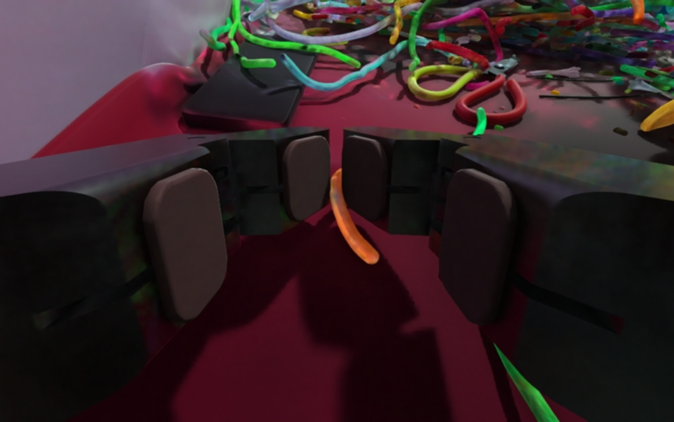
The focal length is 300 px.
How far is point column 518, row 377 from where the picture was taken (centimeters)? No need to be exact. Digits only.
10
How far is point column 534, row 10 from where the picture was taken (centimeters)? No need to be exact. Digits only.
32
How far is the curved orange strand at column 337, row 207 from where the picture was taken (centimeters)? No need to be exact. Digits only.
13
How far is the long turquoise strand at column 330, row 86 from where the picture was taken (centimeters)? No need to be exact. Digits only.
24
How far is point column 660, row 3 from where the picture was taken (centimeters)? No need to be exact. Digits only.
31
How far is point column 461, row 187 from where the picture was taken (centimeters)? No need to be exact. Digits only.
6
